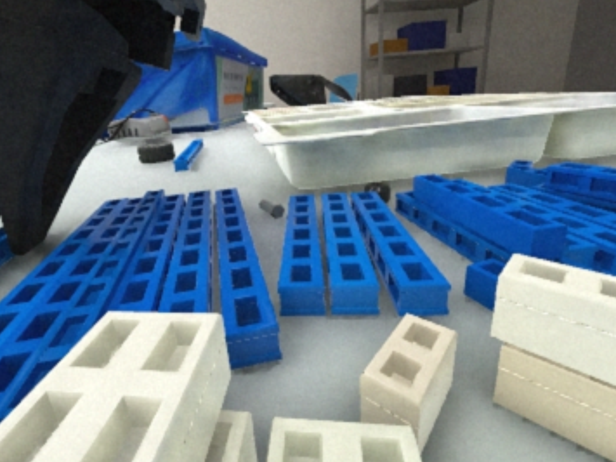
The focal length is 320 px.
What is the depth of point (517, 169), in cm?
13.6
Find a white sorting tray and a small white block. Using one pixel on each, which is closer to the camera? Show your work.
White sorting tray: at (452, 136), depth ≈ 15.5 cm
Small white block: at (533, 299), depth ≈ 4.1 cm
Compare the depths: 4.1 < 15.5
Answer: small white block
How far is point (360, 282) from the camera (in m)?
0.07
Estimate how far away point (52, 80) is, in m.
0.08
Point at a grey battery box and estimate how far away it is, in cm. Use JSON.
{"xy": [125, 132], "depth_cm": 43.0}
